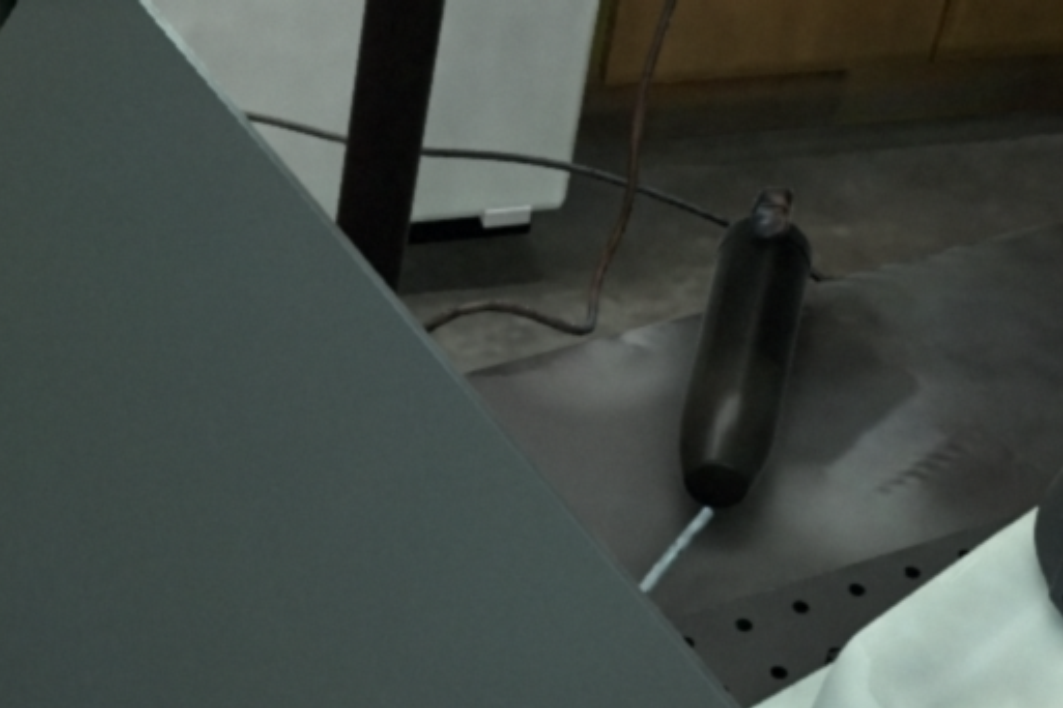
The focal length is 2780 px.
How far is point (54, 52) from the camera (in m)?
0.773
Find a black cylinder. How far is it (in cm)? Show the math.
Pixel: (759, 305)
Edge pixels: (698, 336), (791, 356)
Size in pixels = √((791 − 698)² + (356 − 336)²) = 95 px
Actual size ≈ 3.8 cm
Distance from the camera = focal length × actual size ÷ size in pixels = 2780 × 3.8 ÷ 95 = 111.2 cm
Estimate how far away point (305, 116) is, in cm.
235.4
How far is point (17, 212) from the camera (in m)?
0.776
